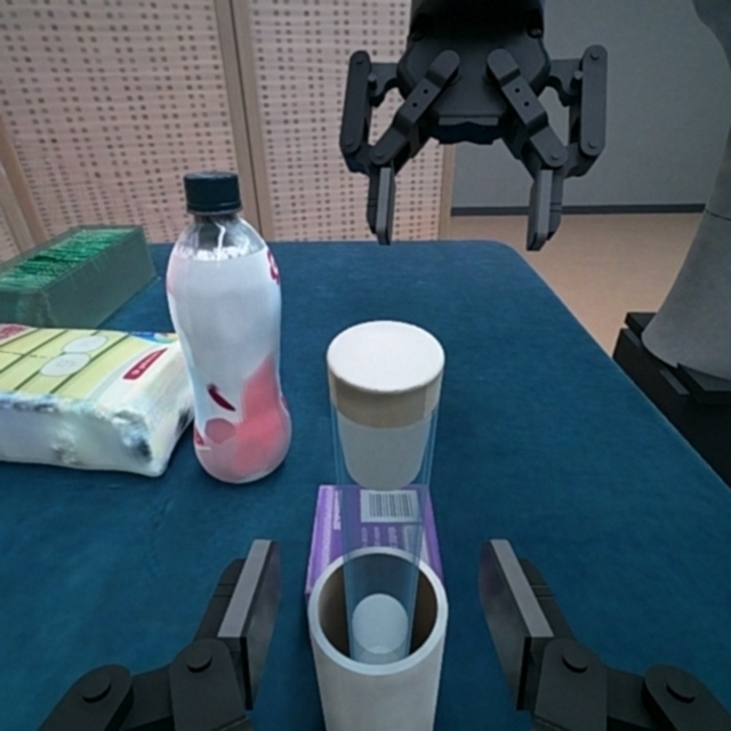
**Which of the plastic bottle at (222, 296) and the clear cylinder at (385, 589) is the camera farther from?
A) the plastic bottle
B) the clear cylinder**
A) the plastic bottle

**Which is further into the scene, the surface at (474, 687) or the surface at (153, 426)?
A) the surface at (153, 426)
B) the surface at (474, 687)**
A) the surface at (153, 426)

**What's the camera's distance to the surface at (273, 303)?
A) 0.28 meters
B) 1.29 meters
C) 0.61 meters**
A) 0.28 meters

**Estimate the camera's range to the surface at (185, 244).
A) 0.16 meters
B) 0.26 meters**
B) 0.26 meters

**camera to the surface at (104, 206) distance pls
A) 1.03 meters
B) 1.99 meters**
A) 1.03 meters

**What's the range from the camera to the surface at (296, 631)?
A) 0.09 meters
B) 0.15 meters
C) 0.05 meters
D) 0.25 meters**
D) 0.25 meters

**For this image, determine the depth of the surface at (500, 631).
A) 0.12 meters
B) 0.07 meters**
A) 0.12 meters

